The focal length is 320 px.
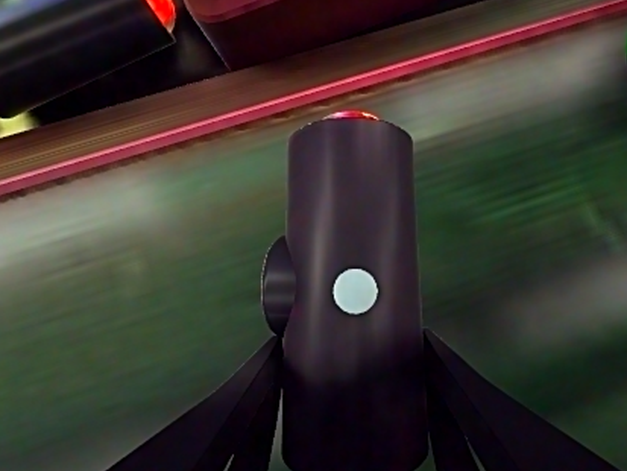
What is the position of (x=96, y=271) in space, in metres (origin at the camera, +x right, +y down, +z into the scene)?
(-0.111, 0.018, 0.190)

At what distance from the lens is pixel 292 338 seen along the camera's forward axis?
9.4cm

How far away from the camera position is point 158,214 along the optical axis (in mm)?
190

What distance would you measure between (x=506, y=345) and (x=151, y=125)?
8.81 inches

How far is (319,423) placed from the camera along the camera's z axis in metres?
0.084

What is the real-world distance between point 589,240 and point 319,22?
192 millimetres

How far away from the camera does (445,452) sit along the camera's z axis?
84 millimetres

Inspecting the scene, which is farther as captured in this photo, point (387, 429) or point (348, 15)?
point (348, 15)

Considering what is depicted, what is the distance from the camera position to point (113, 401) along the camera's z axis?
179 millimetres

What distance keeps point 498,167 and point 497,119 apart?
3.0 cm

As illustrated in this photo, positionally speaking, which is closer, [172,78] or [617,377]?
[617,377]

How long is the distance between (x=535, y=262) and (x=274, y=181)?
0.152 meters

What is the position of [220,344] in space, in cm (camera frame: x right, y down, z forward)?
(-4.5, 5.5, 17.7)

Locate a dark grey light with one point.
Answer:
[11, 75]

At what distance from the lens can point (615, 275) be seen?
156 millimetres

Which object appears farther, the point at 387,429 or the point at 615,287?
the point at 615,287

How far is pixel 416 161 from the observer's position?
0.582 feet

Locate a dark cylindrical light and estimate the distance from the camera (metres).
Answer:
[337, 356], 0.084 metres

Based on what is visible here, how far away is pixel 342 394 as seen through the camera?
0.082 metres
